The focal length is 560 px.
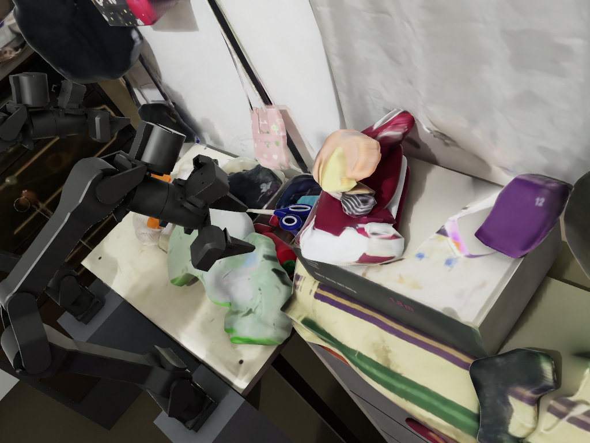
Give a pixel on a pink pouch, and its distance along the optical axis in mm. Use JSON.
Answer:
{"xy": [275, 135], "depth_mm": 1173}

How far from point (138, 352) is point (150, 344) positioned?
3.5cm

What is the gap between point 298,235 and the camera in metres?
0.930

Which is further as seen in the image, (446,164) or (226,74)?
(226,74)

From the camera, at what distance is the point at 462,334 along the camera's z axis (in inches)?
30.20

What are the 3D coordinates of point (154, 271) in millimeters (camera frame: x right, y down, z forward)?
(-341, 120, 1349)

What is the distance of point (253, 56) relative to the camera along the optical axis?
1089mm

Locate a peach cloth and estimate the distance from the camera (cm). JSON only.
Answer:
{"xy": [362, 149], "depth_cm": 80.0}

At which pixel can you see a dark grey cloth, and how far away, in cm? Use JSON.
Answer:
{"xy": [509, 400], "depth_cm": 73.1}

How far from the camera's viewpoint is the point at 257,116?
118.8 cm

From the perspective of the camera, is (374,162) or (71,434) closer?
(374,162)

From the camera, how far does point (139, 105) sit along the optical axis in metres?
1.673

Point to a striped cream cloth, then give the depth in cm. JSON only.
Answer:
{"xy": [435, 375], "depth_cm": 81.1}

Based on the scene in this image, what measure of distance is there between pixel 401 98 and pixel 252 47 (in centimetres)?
34.3

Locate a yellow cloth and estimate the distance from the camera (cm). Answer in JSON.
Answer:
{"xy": [336, 178], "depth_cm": 79.5}

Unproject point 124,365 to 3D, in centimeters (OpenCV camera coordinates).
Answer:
(-26.8, 22.7, 87.8)

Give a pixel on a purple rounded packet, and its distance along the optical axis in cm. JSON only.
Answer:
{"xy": [534, 212], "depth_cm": 75.6}

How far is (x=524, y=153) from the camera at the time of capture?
2.561 feet

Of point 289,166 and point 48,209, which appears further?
point 48,209

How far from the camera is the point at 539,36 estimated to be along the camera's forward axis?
0.619 m

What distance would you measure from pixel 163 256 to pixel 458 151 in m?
0.787

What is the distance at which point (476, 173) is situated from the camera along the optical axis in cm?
89.0

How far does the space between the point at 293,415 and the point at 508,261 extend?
47.80 inches
